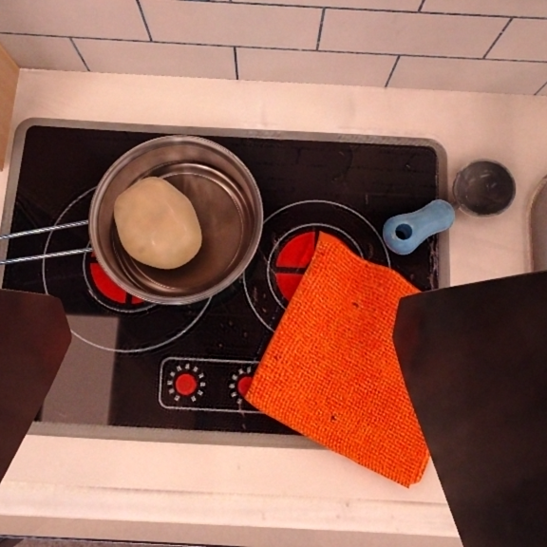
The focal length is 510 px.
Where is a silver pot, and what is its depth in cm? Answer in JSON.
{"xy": [198, 172], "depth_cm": 31.9}
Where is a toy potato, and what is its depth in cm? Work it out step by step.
Position in the image: (164, 216)
Opposite edges: (142, 179), (172, 268)
Size in pixels = sqrt((172 - 142)**2 + (268 - 179)**2) = 94 px
True size ~ 5.3 cm
Distance = focal length * true size / size in pixels = 510 * 5.3 / 94 = 28.8 cm
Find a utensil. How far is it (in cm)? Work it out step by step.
Position in the image: (485, 189)
Opposite edges: (382, 232), (512, 176)
Size in pixels = sqrt((512 - 382)**2 + (232 - 176)**2) = 142 px
True size ~ 9.0 cm
Distance = focal length * true size / size in pixels = 510 * 9.0 / 142 = 32.3 cm
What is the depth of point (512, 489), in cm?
6.0
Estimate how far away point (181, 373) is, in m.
0.299
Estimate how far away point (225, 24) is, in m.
0.283
